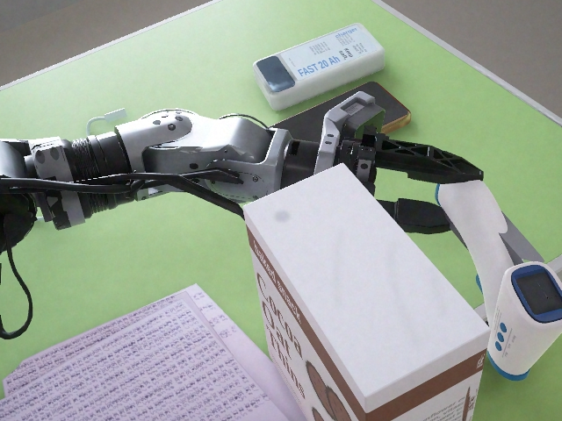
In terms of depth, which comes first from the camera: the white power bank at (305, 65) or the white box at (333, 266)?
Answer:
The white box.
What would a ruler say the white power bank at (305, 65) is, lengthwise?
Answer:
14.9 cm.
